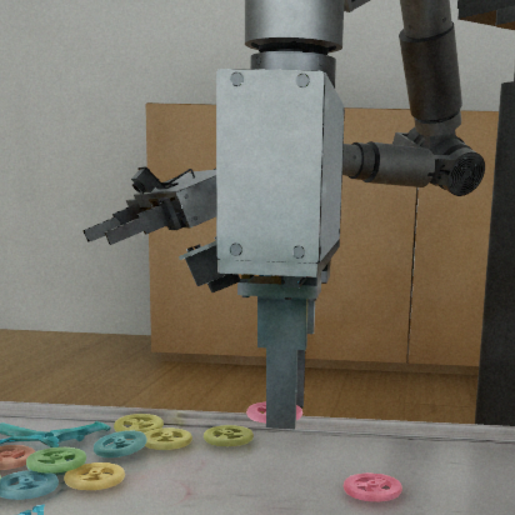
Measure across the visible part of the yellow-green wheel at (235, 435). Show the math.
True span ≈ 3.0 cm
Opposite edges: (204, 435), (253, 435)
Apparent span = 253 − 204 = 49 px
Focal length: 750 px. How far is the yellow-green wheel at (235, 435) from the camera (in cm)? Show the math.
Distance from the camera = focal length × true span / apparent span = 750 × 3.0 / 49 = 45.9 cm
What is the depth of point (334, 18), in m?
0.353
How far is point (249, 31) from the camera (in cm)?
35.7
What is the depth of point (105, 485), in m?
0.383
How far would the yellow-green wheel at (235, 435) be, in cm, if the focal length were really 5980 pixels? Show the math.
Distance from the camera = focal length × true span / apparent span = 5980 × 3.0 / 49 = 366.1 cm
